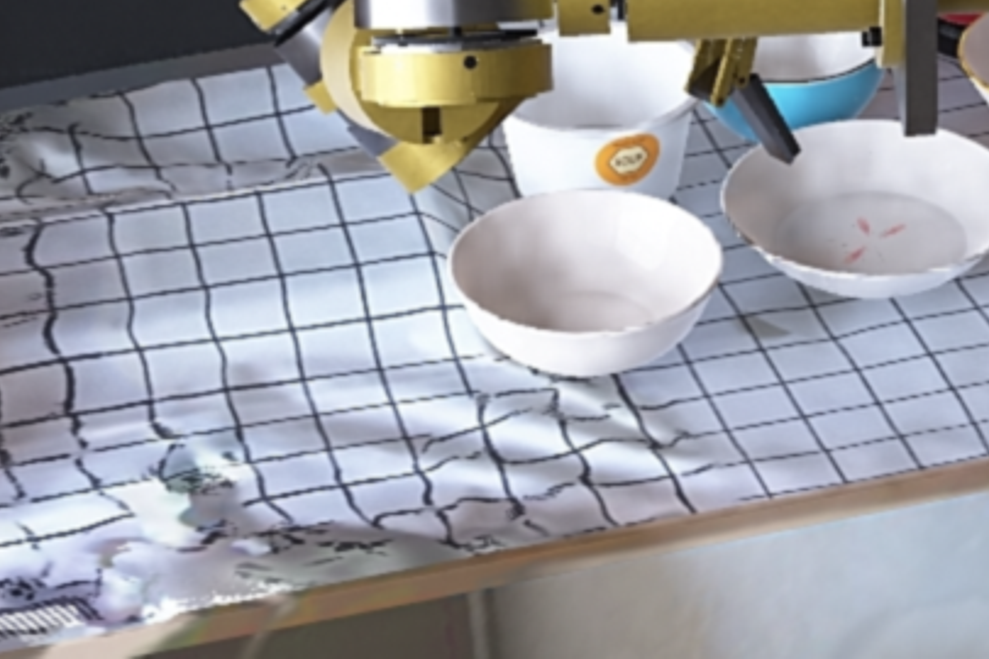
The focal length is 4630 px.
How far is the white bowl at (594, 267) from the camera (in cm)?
279.9
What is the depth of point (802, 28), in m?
2.227
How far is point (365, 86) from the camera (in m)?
2.235
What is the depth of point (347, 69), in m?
2.342
